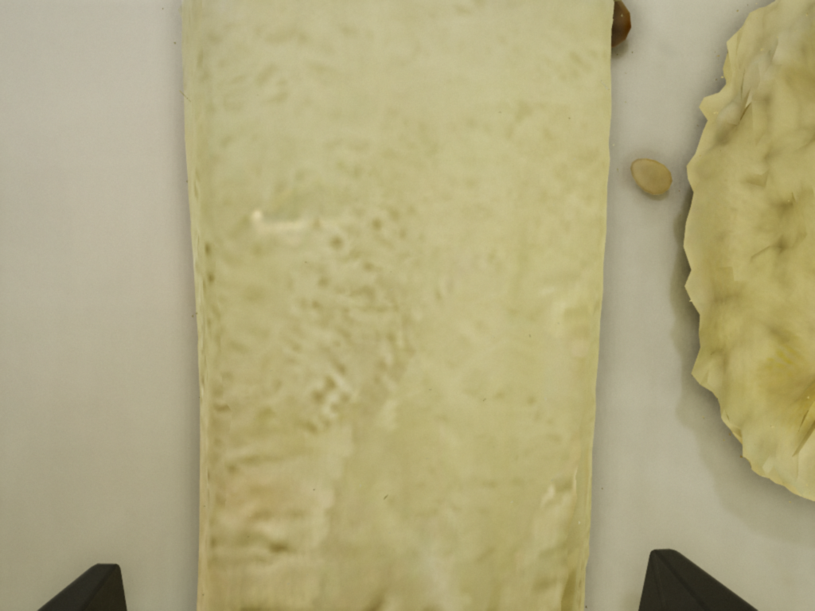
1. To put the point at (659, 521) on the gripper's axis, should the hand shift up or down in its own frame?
Down
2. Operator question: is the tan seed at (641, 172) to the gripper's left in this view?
Nope
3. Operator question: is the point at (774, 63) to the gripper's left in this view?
Nope
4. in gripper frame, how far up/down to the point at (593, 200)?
4.1 centimetres up
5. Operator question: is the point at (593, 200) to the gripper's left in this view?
Nope
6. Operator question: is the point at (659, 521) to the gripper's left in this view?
Nope
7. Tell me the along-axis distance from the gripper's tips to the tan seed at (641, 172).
6.5 centimetres
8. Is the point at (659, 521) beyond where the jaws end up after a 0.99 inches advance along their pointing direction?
Yep
